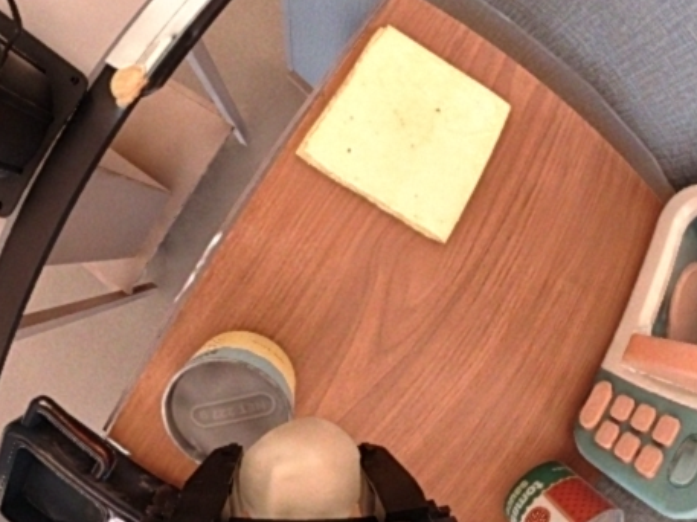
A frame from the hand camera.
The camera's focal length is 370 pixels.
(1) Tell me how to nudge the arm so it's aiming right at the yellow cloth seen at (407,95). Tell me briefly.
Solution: 6.7 centimetres right and 18.4 centimetres up.
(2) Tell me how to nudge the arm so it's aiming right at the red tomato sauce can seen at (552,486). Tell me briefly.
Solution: 18.3 centimetres right and 9.0 centimetres down.
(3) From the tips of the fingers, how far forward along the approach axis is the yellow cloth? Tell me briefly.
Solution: 7.7 centimetres ahead.
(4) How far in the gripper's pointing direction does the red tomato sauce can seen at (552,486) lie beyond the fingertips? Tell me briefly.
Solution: About 5.3 centimetres, forward only.
